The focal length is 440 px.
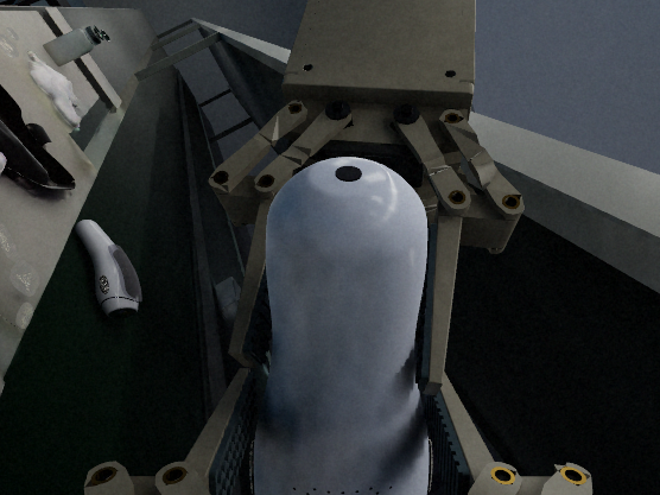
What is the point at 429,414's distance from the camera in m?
0.173

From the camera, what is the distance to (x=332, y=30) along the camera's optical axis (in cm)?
19.7

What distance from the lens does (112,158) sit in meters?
1.203

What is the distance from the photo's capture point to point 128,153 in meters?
1.386

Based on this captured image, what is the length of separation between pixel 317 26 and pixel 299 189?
0.134m

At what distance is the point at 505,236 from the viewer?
6.48 inches

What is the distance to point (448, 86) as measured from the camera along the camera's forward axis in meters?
0.174

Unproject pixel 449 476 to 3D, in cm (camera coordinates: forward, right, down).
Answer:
(14.1, 3.7, 7.0)

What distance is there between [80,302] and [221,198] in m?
0.623

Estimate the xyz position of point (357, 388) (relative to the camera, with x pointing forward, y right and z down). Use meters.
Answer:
(0.140, 0.009, 0.043)

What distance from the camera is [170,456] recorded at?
71.3 cm

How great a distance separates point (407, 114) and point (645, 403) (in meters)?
0.345

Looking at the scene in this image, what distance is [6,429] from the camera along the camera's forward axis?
456mm

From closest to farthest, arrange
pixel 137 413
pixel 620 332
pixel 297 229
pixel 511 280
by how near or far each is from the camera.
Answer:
pixel 297 229, pixel 620 332, pixel 511 280, pixel 137 413

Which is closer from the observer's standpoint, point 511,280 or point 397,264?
point 397,264

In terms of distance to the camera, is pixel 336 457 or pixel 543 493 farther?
pixel 336 457

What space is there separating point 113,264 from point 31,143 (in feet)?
0.744
